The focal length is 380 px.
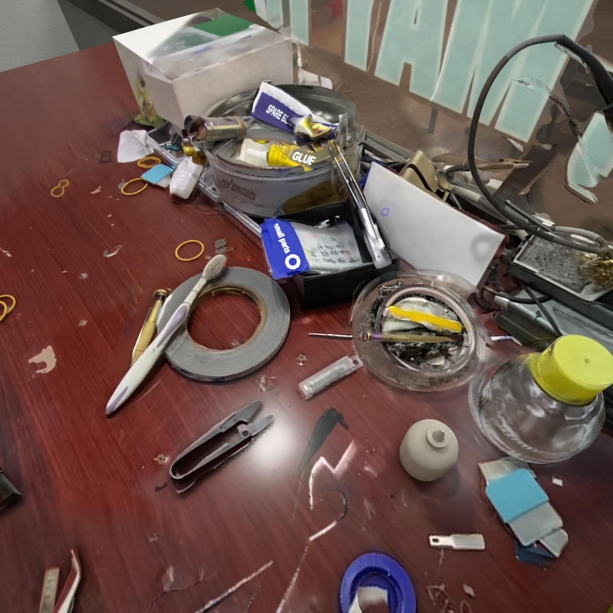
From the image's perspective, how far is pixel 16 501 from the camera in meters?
0.309

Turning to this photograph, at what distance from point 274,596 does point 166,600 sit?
7.5cm

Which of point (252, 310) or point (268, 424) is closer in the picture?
point (268, 424)

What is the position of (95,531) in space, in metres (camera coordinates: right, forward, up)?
(-0.162, 0.294, -0.173)

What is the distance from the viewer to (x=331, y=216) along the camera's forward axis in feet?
1.482

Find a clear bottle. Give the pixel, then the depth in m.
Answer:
[553, 432], 0.271 m

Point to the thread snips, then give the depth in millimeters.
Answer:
(201,468), 310 millimeters

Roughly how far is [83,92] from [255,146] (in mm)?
491

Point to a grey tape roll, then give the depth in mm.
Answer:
[276,329], 388 mm

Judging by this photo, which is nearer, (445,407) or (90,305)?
(445,407)

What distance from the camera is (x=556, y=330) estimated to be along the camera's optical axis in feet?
1.115

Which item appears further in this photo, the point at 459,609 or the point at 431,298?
the point at 431,298

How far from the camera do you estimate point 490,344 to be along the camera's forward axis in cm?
37.9

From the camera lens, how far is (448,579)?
0.883ft

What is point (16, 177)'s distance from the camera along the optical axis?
1.887 feet

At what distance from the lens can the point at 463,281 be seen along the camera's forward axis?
39.6 cm

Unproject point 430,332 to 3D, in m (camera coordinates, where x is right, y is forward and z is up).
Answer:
(0.120, 0.370, -0.025)

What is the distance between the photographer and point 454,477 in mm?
308

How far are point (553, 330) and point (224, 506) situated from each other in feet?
1.040

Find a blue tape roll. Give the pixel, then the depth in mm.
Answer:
[349, 583], 265 mm

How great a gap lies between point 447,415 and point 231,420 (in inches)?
7.47
